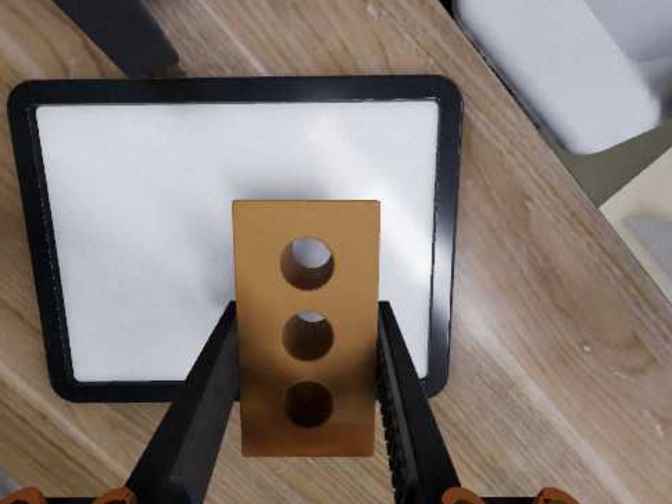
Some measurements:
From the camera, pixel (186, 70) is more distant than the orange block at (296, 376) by 6.9 cm.
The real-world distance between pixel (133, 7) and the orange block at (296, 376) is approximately 13.6 cm.
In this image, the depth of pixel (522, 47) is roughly 37.5 cm.
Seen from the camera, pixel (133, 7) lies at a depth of 9.0 cm.
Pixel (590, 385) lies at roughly 22.7 cm from the camera.
